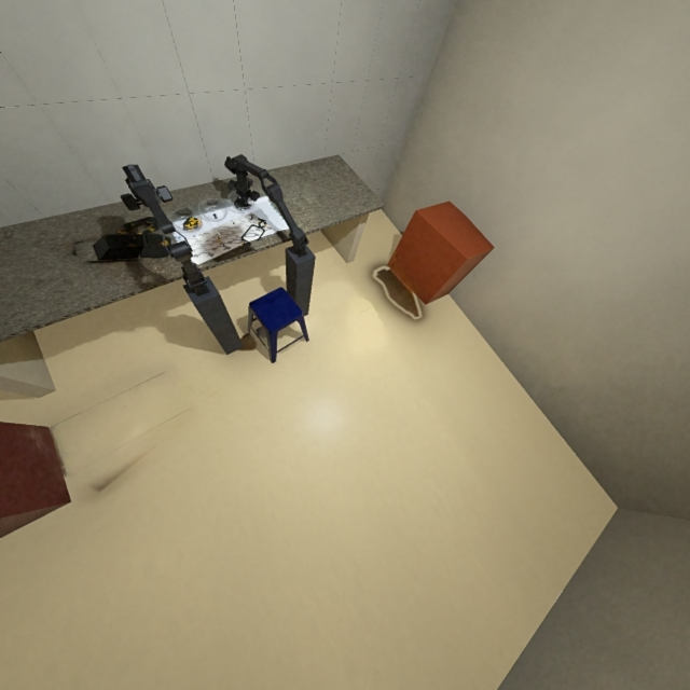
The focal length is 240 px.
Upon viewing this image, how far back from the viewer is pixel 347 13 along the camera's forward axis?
1.352 m

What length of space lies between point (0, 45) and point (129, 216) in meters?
0.628

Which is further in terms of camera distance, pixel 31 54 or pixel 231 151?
pixel 231 151

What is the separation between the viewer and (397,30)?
156.2cm

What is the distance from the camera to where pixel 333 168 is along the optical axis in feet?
6.423

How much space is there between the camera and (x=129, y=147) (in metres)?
1.272

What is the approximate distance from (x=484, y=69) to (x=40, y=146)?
258.2 centimetres

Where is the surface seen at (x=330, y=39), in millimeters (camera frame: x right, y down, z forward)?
(-84, -1758, 1399)

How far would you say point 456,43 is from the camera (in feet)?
5.658

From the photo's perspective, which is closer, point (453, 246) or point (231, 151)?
point (231, 151)

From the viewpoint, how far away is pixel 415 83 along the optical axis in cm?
193.5

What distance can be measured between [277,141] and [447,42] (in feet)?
4.756

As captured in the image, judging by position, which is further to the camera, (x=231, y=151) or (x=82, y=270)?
(x=231, y=151)

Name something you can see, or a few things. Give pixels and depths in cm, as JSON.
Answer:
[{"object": "blue stool", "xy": [284, 312], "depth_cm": 169.5}, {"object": "printed paper sheet", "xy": [230, 242], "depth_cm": 147.1}, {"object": "clear bowl", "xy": [220, 206], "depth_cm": 155.2}]

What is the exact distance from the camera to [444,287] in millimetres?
2332

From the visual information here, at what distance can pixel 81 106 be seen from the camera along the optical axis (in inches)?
42.41

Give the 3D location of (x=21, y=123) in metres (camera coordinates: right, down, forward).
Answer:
(-1.362, -0.931, 1.022)

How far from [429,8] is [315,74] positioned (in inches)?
35.09
